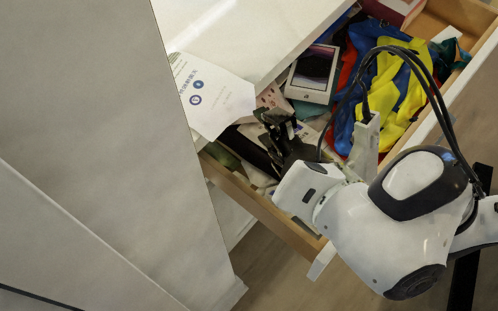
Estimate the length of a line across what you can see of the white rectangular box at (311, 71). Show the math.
Physical size ≈ 9.7 cm
Edge pixels: (291, 67), (333, 76)
Size in pixels = √((333 - 291)² + (76 - 67)²) = 43 px
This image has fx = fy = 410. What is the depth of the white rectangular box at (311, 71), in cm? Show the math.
Distance from the camera = focal length × physical size / size in pixels = 410 × 9.7 / 43 = 92.5 cm
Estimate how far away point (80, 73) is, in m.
0.31
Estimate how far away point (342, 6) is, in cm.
84.8
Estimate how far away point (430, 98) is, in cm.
37.6
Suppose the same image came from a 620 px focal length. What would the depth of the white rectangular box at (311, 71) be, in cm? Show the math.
Distance from the camera = focal length × physical size / size in pixels = 620 × 9.7 / 43 = 139.9 cm
